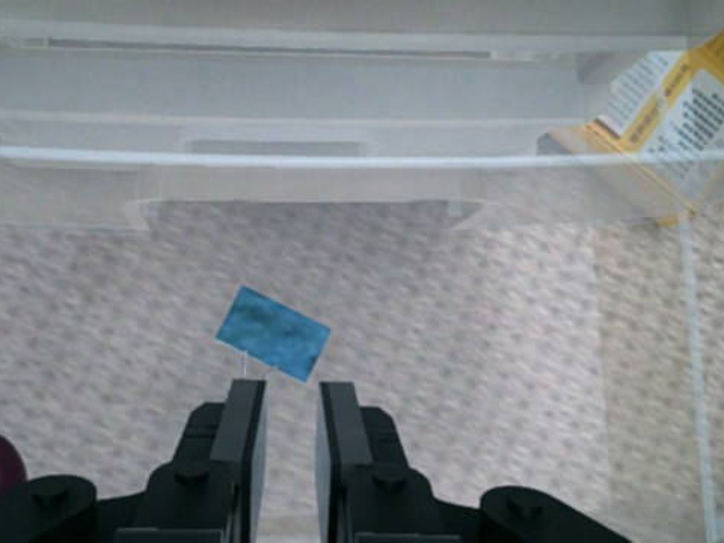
- estimated depth of point 127,540: 8.3 cm
- point 711,439/point 128,536 closer to camera: point 128,536
- more distant: point 62,487 or point 5,439: point 5,439
